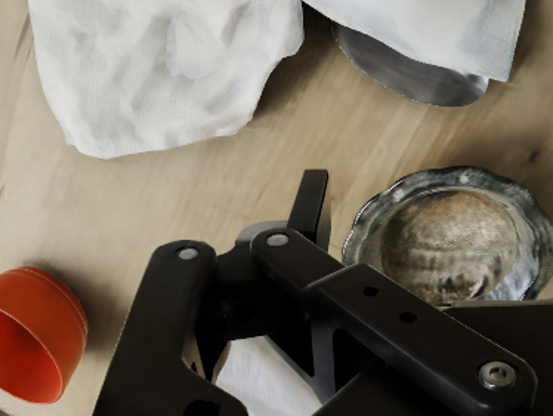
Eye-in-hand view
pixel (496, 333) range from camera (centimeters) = 8.4
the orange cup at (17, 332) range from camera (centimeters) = 31.7
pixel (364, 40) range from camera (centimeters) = 20.0
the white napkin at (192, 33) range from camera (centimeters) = 21.4
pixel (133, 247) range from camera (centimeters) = 27.5
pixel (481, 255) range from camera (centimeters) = 23.5
